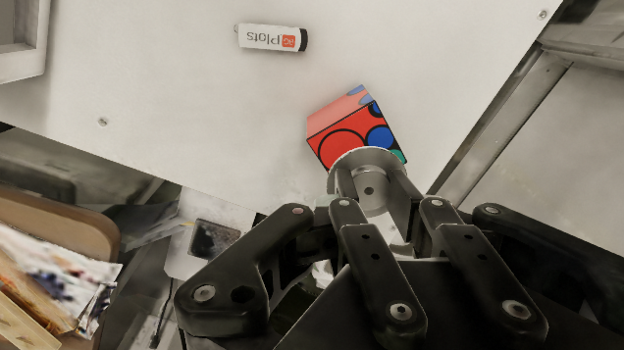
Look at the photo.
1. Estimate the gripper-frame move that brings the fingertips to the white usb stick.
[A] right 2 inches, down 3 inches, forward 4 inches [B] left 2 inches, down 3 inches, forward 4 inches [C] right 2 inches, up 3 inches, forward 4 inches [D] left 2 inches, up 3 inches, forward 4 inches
[D]
